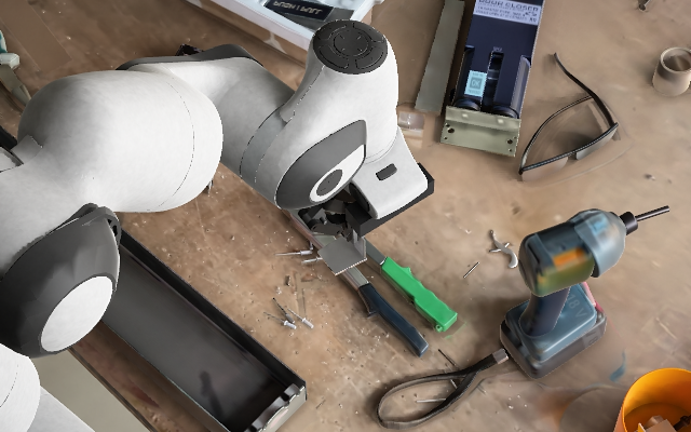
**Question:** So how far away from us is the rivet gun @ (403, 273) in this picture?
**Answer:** ~1.89 meters

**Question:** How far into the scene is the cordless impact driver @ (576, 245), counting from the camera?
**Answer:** ~1.65 meters

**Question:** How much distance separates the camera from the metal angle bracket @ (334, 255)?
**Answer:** ~1.79 meters

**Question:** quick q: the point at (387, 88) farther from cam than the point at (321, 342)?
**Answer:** nope

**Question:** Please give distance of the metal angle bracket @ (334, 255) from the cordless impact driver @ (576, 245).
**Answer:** ~0.28 meters

